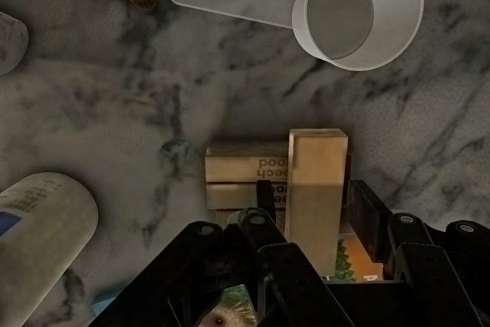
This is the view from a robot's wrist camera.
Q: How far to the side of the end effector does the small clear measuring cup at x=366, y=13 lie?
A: 3cm right
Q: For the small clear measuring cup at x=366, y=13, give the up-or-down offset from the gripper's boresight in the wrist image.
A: 9cm up
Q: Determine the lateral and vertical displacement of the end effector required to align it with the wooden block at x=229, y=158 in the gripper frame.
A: 4cm left and 2cm up
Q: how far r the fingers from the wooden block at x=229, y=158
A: around 4cm
